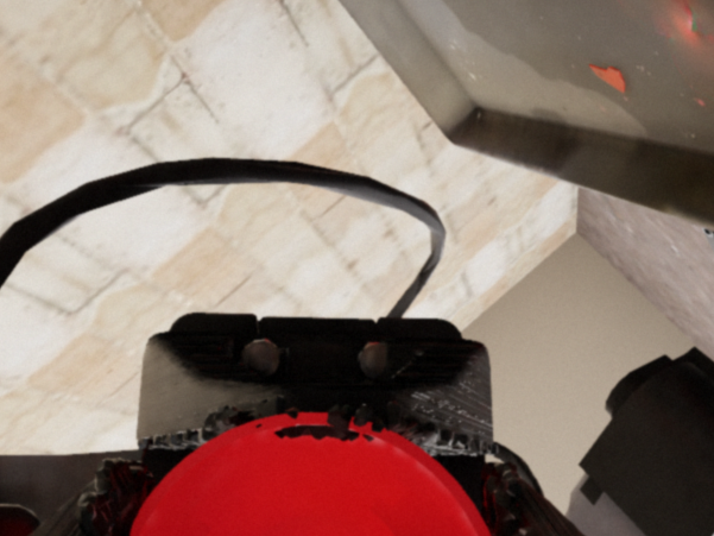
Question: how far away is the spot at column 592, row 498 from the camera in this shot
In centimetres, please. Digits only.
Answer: 41.3

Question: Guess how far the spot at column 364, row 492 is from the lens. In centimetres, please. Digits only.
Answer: 10.7

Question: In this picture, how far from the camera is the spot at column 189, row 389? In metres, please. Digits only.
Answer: 0.126

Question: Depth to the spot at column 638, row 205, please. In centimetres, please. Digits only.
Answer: 48.0

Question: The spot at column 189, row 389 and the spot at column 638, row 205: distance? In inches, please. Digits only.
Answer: 15.9

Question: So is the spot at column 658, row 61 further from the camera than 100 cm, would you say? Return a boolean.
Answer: False

